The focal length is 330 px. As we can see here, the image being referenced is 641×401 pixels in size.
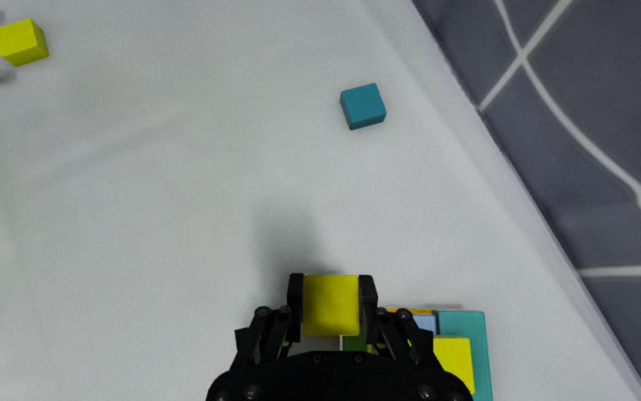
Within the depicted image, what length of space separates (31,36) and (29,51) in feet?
0.04

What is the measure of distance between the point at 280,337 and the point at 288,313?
0.044ft

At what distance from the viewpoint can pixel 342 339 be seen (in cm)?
21.4

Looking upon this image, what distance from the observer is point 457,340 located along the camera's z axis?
201mm

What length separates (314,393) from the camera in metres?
0.11

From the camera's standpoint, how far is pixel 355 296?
0.578 ft

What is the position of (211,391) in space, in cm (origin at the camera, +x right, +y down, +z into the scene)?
(-3.7, 6.5, 11.3)

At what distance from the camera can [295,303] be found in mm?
161

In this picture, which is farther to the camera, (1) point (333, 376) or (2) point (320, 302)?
(2) point (320, 302)

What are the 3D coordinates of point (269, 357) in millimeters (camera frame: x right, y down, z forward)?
(-20, 61, 130)

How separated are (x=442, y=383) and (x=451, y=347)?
0.303 ft

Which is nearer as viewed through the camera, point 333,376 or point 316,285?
point 333,376

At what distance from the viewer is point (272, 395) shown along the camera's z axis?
4.43 inches

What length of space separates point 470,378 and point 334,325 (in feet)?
0.31

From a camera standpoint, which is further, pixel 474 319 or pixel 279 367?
pixel 474 319

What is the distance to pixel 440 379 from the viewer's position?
11.9cm

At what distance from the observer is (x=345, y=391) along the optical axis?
0.11m
